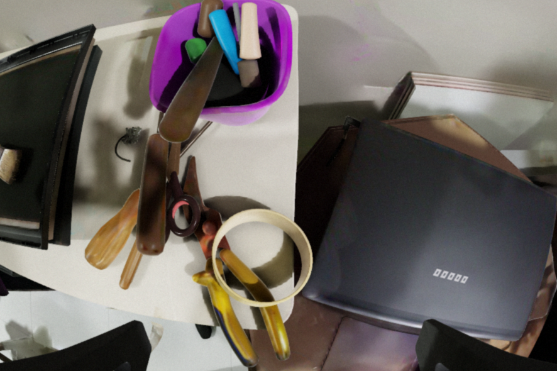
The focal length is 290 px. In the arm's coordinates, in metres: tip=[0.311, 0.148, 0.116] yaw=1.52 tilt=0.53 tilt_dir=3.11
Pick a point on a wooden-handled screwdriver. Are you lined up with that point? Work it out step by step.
Wooden-handled screwdriver: at (106, 244)
Going straight down, the gripper lands at: (288, 285)
Gap right in the image ≈ -0.179 m
Gap up in the image ≈ 0.025 m
Image right, in the arm's axes = (cos(yaw), sin(yaw)) = (cos(1.52), sin(1.52)) = (0.051, 0.999)
Image up, in the arm's axes = (-sin(yaw), cos(yaw)) = (-0.999, 0.051)
Move = gap right · image right + gap up · image up = -0.179 · (0.051, 0.999) + 0.025 · (-0.999, 0.051) = (-0.034, -0.178) m
New position = tip + move = (0.311, 0.148) + (-0.034, -0.178) = (0.277, -0.030) m
Distance to move = √((-0.034)² + (-0.178)²) = 0.181 m
Lined up (within 0.02 m)? 0.181 ≥ 0.02, so no
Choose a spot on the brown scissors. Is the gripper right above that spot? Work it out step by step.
Brown scissors: at (181, 198)
Going straight down, the gripper lands at: (288, 285)
Gap right in the image ≈ -0.099 m
Gap up in the image ≈ 0.078 m
Image right, in the arm's axes = (cos(yaw), sin(yaw)) = (cos(1.52), sin(1.52)) = (0.051, 0.999)
Image up, in the arm's axes = (-sin(yaw), cos(yaw)) = (-0.999, 0.051)
Move = gap right · image right + gap up · image up = -0.099 · (0.051, 0.999) + 0.078 · (-0.999, 0.051) = (-0.083, -0.095) m
New position = tip + move = (0.311, 0.148) + (-0.083, -0.095) = (0.228, 0.053) m
Distance to move = √((-0.083)² + (-0.095)²) = 0.126 m
Lined up (within 0.02 m)? 0.126 ≥ 0.02, so no
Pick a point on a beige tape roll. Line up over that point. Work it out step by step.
Beige tape roll: at (298, 239)
Going straight down, the gripper lands at: (288, 285)
Gap right in the image ≈ 0.010 m
Gap up in the image ≈ 0.044 m
Image right, in the arm's axes = (cos(yaw), sin(yaw)) = (cos(1.52), sin(1.52)) = (0.051, 0.999)
Image up, in the arm's axes = (-sin(yaw), cos(yaw)) = (-0.999, 0.051)
Move = gap right · image right + gap up · image up = 0.010 · (0.051, 0.999) + 0.044 · (-0.999, 0.051) = (-0.043, 0.012) m
New position = tip + move = (0.311, 0.148) + (-0.043, 0.012) = (0.268, 0.160) m
Distance to move = √((-0.043)² + 0.012²) = 0.045 m
Lined up to begin with (within 0.02 m)? 0.045 ≥ 0.02, so no
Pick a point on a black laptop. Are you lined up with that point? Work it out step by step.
Black laptop: at (461, 217)
Going straight down, the gripper lands at: (288, 285)
Gap right in the image ≈ 0.209 m
Gap up in the image ≈ 0.061 m
Image right, in the arm's axes = (cos(yaw), sin(yaw)) = (cos(1.52), sin(1.52)) = (0.051, 0.999)
Image up, in the arm's axes = (-sin(yaw), cos(yaw)) = (-0.999, 0.051)
Move = gap right · image right + gap up · image up = 0.209 · (0.051, 0.999) + 0.061 · (-0.999, 0.051) = (-0.050, 0.212) m
New position = tip + move = (0.311, 0.148) + (-0.050, 0.212) = (0.261, 0.360) m
Distance to move = √((-0.050)² + 0.212²) = 0.218 m
Lined up (within 0.02 m)? 0.218 ≥ 0.02, so no
